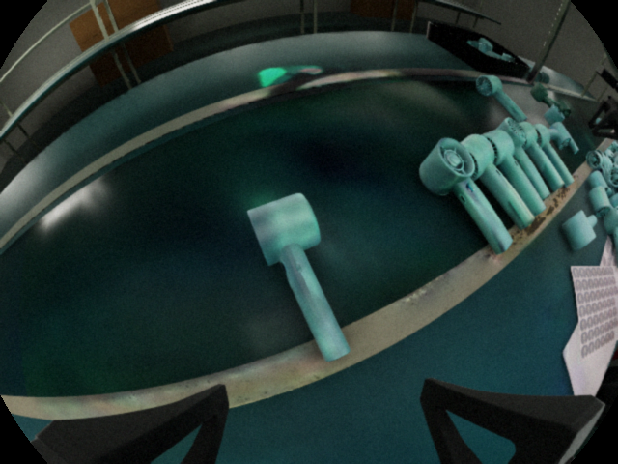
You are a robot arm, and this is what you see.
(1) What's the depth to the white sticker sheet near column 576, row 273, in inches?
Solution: Roughly 8.2 in.
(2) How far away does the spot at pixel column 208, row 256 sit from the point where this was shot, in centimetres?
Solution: That's 24.0 cm.
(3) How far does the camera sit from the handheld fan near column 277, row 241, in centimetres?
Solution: It's 19.6 cm away.
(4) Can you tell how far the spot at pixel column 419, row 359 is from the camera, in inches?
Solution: 7.5 in, roughly.
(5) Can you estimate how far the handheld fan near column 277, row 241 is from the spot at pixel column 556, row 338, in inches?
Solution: Somewhere around 15.3 in.
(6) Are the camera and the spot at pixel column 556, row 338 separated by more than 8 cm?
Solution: yes
